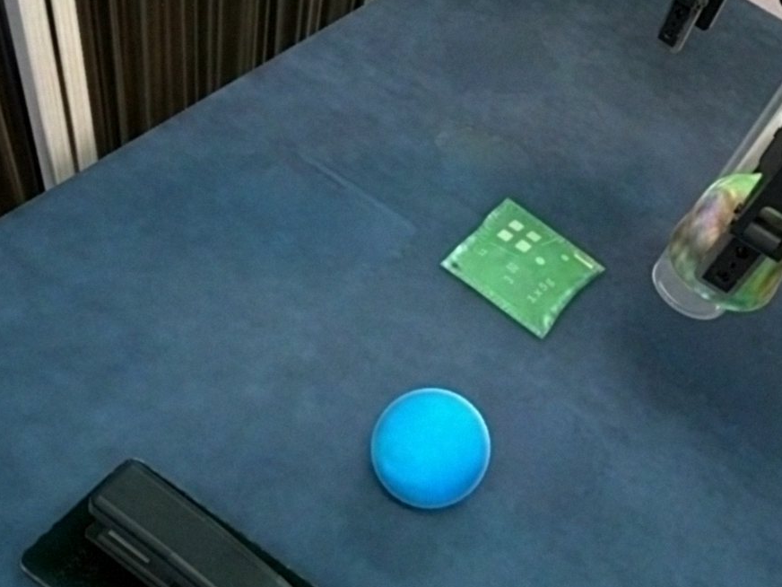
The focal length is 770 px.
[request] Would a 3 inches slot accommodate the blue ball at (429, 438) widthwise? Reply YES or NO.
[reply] YES
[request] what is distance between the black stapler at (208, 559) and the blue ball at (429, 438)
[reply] 4.7 inches
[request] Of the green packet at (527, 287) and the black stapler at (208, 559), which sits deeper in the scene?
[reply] the green packet
